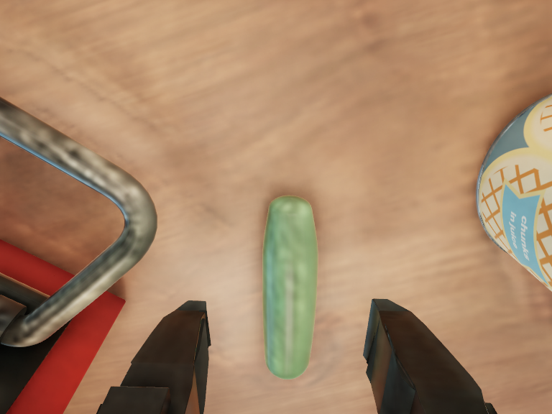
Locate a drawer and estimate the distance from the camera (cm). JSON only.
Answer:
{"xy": [37, 313], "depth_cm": 11.4}

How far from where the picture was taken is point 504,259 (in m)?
0.157

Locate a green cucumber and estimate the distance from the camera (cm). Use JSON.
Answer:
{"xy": [283, 238], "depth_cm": 13.3}

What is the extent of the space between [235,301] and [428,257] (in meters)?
0.077

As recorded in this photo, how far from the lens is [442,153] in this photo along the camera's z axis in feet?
0.464

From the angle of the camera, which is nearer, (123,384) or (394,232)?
(123,384)

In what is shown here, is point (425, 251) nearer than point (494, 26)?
No

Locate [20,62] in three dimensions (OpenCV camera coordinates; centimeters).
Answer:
(-8.0, -4.6, 13.0)

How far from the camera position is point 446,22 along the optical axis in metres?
0.126

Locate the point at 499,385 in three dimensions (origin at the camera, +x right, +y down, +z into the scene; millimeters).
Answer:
(98, 78, 180)

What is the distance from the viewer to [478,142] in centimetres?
14.0

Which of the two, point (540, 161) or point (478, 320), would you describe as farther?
point (478, 320)

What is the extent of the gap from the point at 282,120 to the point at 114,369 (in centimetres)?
12.7

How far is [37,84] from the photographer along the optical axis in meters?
0.132

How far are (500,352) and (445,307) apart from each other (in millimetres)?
35

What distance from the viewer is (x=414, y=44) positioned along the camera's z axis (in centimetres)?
12.8

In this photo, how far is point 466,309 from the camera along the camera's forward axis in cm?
16.5

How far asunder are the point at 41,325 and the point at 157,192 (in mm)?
55

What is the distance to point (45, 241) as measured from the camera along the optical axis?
15.3 centimetres
